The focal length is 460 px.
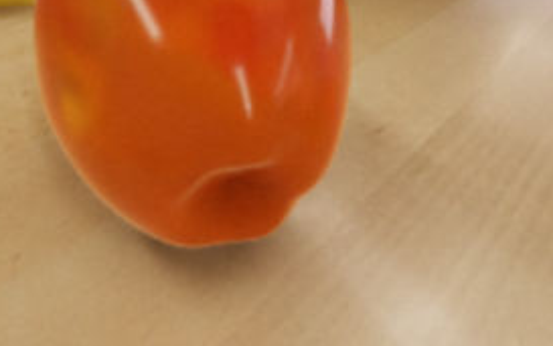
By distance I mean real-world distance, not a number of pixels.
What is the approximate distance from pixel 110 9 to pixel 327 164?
0.05 meters

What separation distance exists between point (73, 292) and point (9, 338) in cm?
1.5

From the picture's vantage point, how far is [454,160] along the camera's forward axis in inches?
6.08

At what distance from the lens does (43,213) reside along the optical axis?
113mm

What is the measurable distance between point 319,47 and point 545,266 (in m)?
0.08

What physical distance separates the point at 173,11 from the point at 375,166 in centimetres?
8.9

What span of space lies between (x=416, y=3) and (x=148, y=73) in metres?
0.23

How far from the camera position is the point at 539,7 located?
0.901ft

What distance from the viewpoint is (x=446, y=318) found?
111 millimetres

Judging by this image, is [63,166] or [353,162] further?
[353,162]

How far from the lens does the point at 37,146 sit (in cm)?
13.1

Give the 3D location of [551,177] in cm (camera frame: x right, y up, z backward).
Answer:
(7.9, 0.1, -15.5)

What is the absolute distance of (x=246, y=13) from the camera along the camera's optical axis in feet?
0.26

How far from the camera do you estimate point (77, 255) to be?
0.11 meters

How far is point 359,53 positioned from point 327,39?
0.397 ft

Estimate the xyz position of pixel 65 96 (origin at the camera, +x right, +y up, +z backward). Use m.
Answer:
(-0.040, 0.015, -0.082)

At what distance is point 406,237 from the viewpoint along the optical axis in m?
0.13

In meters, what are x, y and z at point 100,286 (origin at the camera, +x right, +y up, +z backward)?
(-0.040, -0.024, -0.102)

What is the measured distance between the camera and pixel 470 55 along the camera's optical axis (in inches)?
8.47
